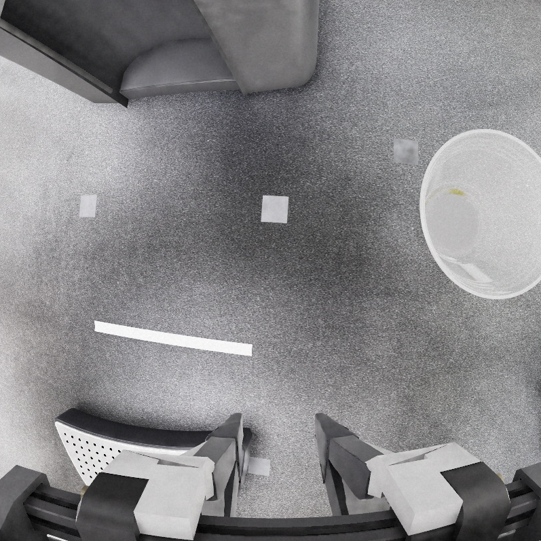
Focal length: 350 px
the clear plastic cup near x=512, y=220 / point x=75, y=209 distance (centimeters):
36
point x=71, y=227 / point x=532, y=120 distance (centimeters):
42
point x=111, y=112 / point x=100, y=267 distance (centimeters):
14
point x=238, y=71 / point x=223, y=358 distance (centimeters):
22
